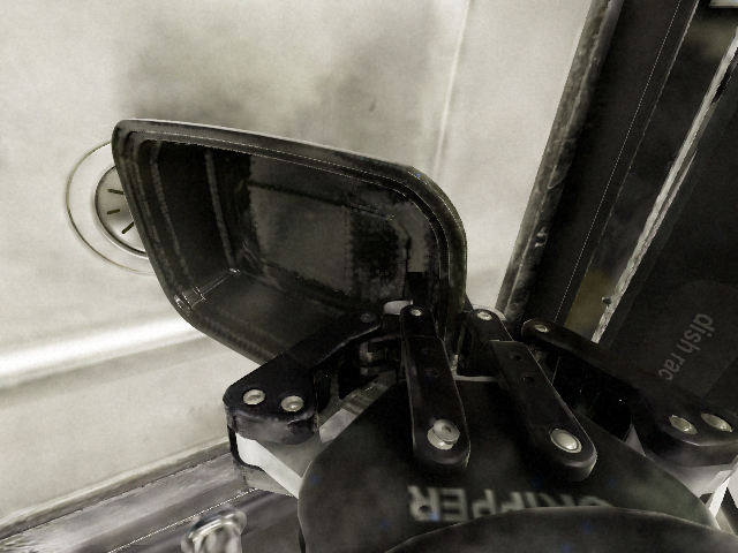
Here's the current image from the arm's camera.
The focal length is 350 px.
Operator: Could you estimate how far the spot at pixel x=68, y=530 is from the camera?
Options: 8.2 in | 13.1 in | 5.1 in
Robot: 8.2 in
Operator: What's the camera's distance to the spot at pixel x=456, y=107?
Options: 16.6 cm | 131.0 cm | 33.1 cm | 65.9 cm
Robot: 33.1 cm
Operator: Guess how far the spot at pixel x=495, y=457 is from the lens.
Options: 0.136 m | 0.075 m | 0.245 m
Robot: 0.075 m
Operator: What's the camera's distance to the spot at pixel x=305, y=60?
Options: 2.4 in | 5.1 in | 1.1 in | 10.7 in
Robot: 10.7 in
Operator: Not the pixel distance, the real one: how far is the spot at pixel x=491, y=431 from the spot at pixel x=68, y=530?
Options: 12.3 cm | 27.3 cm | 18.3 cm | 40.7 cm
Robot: 27.3 cm
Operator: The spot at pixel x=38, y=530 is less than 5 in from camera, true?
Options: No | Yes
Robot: No
